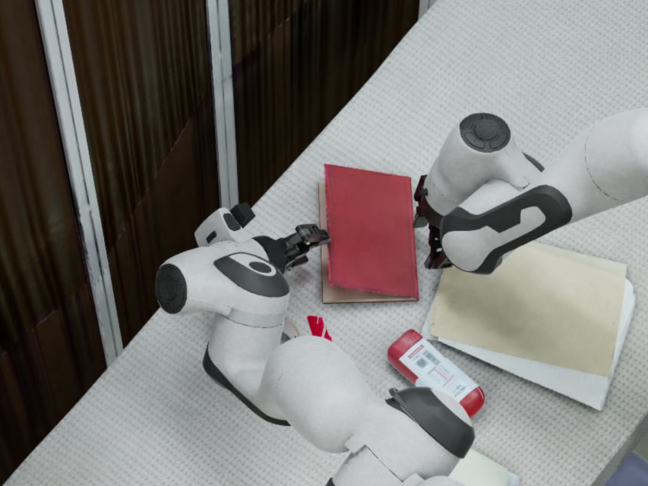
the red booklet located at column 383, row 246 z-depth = 3.0 m
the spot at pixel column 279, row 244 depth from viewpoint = 2.9 m
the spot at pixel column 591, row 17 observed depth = 3.3 m
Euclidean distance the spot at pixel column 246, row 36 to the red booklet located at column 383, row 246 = 0.5 m
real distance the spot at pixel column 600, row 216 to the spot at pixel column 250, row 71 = 0.7 m
